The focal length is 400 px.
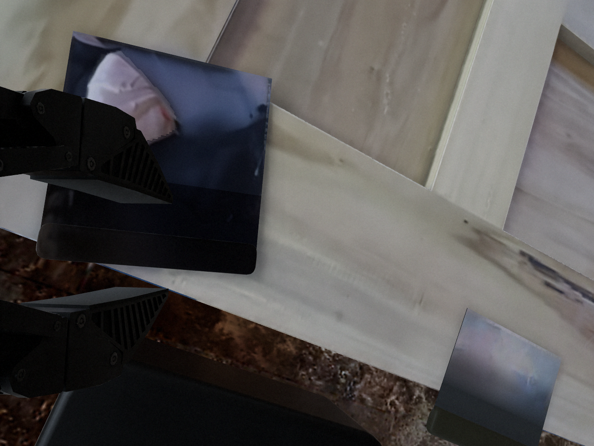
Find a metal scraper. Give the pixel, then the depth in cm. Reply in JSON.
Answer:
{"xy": [515, 371], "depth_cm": 32.4}

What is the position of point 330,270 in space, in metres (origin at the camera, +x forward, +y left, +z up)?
(0.280, -0.023, -0.033)

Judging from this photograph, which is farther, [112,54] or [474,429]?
[474,429]

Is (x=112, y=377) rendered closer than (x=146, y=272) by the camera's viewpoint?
Yes

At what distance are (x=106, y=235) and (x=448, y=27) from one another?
32.3 cm

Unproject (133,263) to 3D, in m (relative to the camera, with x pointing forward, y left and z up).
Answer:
(0.231, 0.094, -0.023)

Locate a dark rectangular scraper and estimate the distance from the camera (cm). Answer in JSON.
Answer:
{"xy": [226, 140], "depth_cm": 26.0}

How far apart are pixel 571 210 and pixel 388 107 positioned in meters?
0.211

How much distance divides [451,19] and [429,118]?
9.6 cm

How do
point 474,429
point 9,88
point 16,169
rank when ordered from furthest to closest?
point 474,429 → point 9,88 → point 16,169

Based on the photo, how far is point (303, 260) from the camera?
0.899ft

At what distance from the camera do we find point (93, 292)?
17.4 cm

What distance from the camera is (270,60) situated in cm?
29.3

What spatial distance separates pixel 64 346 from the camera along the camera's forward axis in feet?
0.399

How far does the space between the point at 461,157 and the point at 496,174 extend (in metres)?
0.038

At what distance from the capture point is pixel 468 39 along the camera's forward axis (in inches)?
14.02

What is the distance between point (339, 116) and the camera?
308 millimetres

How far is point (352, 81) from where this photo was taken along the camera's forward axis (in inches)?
12.37

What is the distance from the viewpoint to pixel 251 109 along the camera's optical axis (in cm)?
26.8
